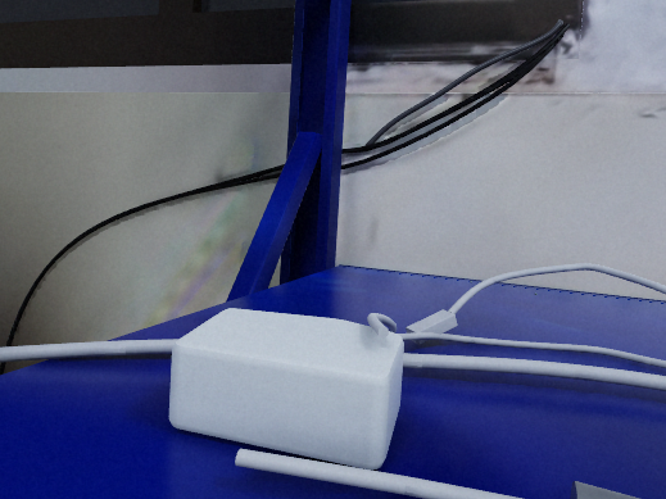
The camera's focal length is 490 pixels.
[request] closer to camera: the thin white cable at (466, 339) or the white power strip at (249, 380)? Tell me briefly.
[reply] The white power strip, it seems.
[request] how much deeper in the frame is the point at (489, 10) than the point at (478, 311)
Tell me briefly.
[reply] Looks like 114 millimeters.
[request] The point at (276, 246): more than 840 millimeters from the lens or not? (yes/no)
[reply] no
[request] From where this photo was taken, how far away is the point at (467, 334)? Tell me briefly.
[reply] It's roughly 279 millimeters from the lens.
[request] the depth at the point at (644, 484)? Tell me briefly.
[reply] The depth is 136 millimeters.
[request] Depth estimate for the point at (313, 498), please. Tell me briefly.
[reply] Estimated at 130 millimeters.
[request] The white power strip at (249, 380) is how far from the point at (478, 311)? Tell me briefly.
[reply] About 224 millimeters, straight-line.
